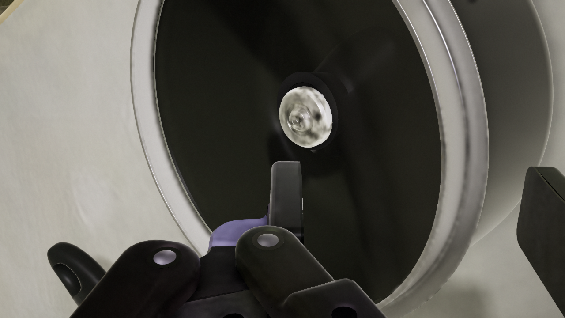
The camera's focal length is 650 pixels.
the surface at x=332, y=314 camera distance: 9.2 centimeters.
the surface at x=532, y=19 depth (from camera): 20.6 centimeters.
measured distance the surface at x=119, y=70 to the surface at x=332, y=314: 34.2 centimeters.
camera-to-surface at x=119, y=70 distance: 40.7 centimeters.
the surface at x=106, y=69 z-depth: 41.7 centimeters.
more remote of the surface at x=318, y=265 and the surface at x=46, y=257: The surface at x=46, y=257.
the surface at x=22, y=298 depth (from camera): 63.5 centimeters.
